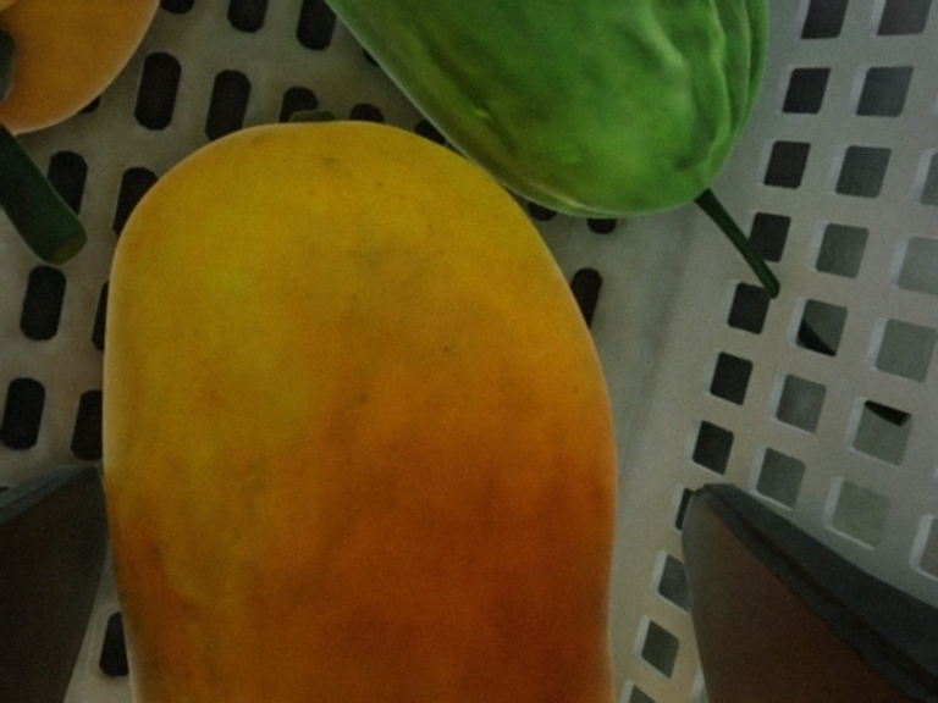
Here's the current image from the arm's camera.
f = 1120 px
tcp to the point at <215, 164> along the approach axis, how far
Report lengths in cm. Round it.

1

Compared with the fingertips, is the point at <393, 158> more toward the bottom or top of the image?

Top

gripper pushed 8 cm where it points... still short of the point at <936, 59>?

Nope

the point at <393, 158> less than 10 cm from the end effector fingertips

Yep

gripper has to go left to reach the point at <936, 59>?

Nope

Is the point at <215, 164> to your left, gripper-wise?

Yep

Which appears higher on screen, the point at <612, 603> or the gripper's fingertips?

The gripper's fingertips

